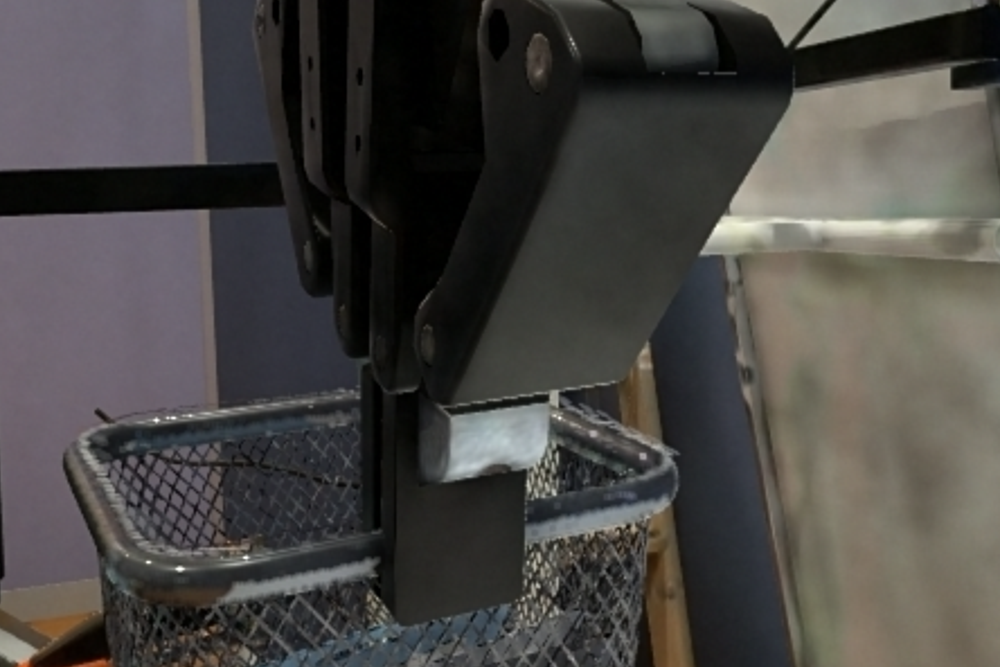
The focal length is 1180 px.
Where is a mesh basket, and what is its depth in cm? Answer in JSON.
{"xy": [138, 553], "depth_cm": 17.2}
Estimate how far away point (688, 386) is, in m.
1.67
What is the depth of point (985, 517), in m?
0.73
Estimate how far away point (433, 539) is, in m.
0.18
